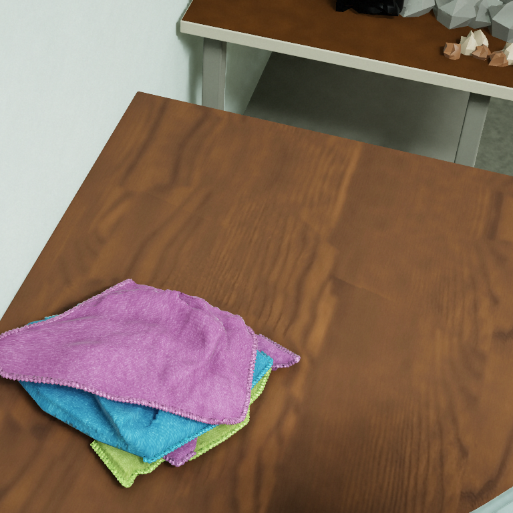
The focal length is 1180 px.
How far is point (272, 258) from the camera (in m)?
1.403
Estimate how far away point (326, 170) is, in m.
1.518
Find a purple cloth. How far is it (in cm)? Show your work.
Position in the image: (148, 368)
Edges: (38, 321), (253, 370)
Size in the image = √((253 − 38)² + (370 − 321)²) = 221 px
Physical size ≈ 23.4 cm
Distance from the camera = focal length × physical size ÷ size in the image = 1180 × 23.4 ÷ 221 = 124.9 cm
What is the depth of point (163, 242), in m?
1.415
